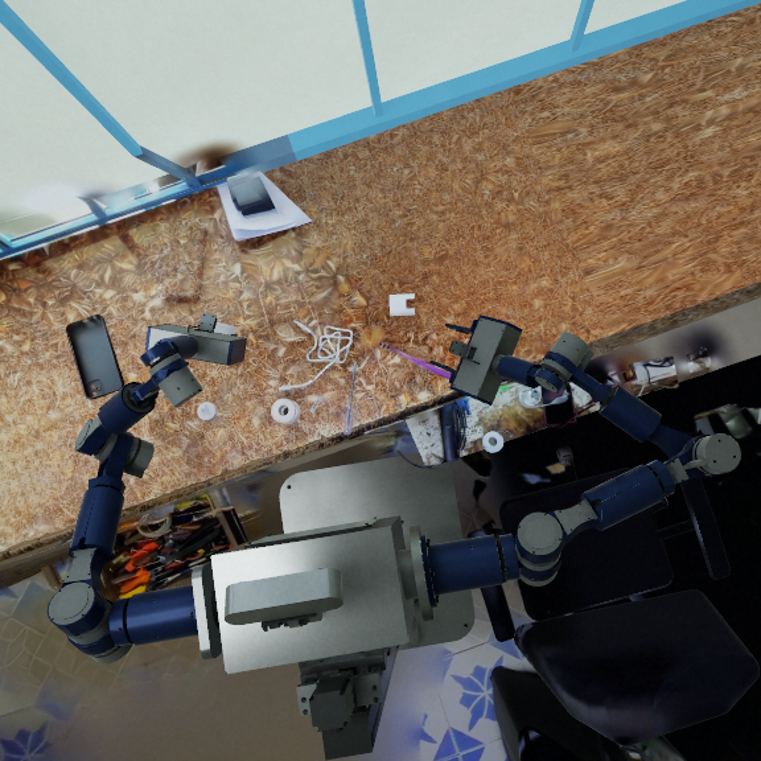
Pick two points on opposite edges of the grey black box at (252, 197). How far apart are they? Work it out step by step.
True size: about 8.1 cm
Edges: (245, 181), (261, 216)
Size in the image = sqrt((261 - 245)^2 + (216 - 181)^2) = 38 px
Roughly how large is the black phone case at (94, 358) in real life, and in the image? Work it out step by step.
True size: about 16.9 cm
Edges: (82, 319), (106, 394)
Size in the image = sqrt((106 - 82)^2 + (394 - 319)^2) = 79 px
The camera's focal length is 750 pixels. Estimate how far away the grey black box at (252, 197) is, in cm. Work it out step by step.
Depth = focal length * true size / size in the image = 750 * 8.1 / 38 = 159.9 cm
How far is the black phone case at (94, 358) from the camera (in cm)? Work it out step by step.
Depth = focal length * true size / size in the image = 750 * 16.9 / 79 = 160.4 cm
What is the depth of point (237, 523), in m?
2.173
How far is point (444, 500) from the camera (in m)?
2.220
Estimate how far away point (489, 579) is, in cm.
120.8
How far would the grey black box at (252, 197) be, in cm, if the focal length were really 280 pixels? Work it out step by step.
Depth = focal length * true size / size in the image = 280 * 8.1 / 38 = 59.7 cm
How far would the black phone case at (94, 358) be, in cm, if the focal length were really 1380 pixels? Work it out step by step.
Depth = focal length * true size / size in the image = 1380 * 16.9 / 79 = 295.2 cm
